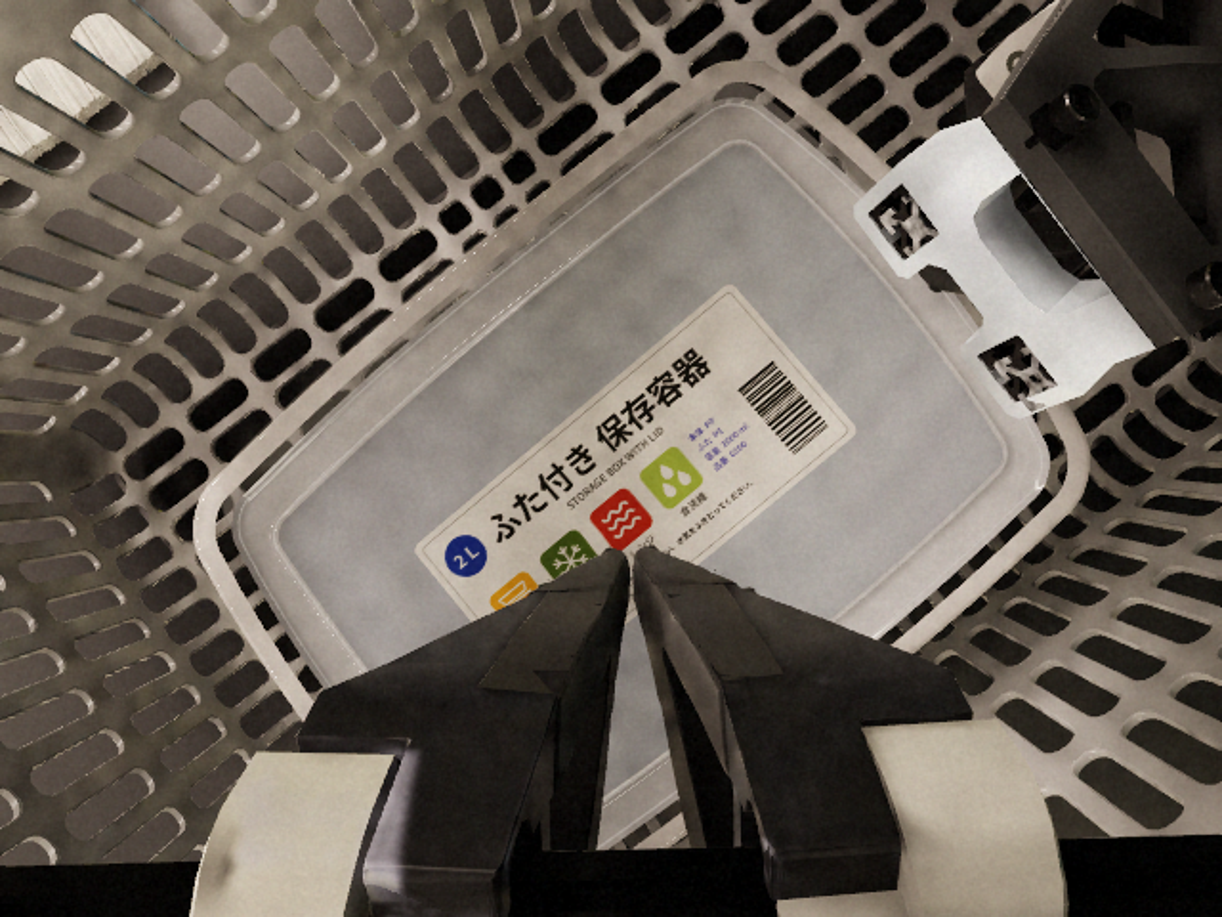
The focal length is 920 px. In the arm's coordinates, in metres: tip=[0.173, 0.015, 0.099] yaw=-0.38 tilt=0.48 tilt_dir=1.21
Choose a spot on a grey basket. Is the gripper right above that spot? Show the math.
Grey basket: pixel (58, 449)
Where the gripper would land: (625, 526)
Offset right in the image ≈ -0.198 m
Offset up in the image ≈ 0.025 m
Image right, in the arm's axes = (cos(yaw), sin(yaw)) = (cos(-0.38), sin(-0.38)) = (0.929, -0.371)
Image up, in the arm's axes = (-sin(yaw), cos(yaw)) = (0.371, 0.929)
Move = offset right × image right + offset up × image up = -0.198 × (0.929, -0.371) + 0.025 × (0.371, 0.929) = (-0.175, 0.097) m
Goal = tip + move = (0.173, 0.015) + (-0.175, 0.097) = (-0.002, 0.112) m
Length of the move = √((-0.175)² + 0.097²) = 0.200 m
Lined up (within 0.02 m)? 0.200 ≥ 0.02, so no
